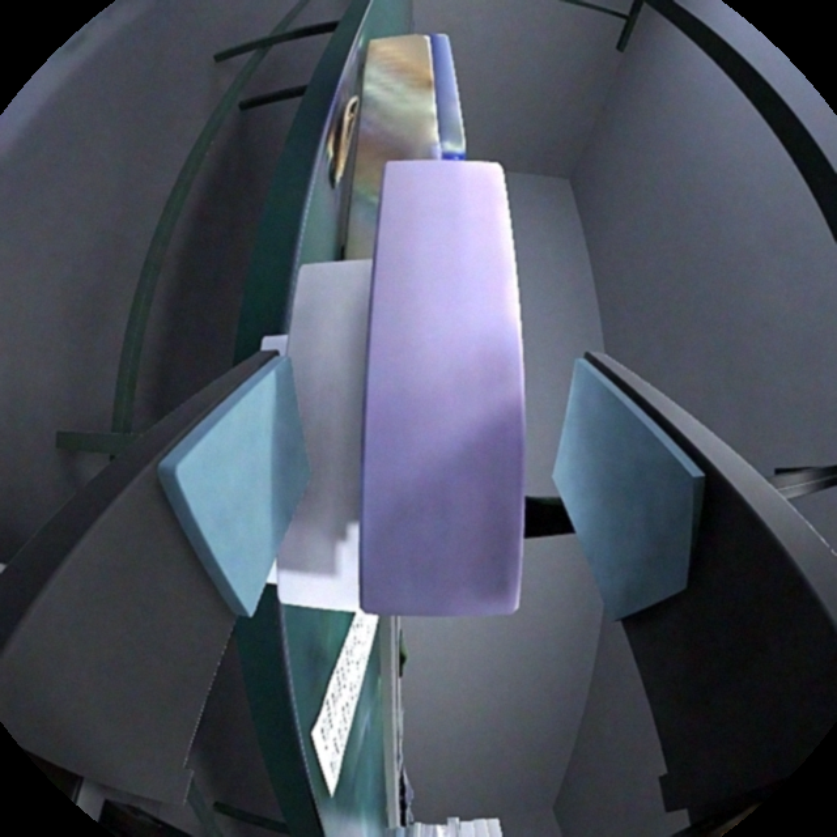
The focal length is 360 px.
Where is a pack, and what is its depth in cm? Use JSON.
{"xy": [437, 345], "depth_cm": 6.6}
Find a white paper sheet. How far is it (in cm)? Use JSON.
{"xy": [351, 666], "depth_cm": 27.6}
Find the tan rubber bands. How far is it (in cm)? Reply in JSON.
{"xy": [344, 135], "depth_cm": 21.0}
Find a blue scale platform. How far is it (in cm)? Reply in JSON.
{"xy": [446, 86], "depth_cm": 23.7}
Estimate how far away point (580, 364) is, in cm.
6.1
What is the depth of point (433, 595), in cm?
5.9
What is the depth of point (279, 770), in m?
0.14
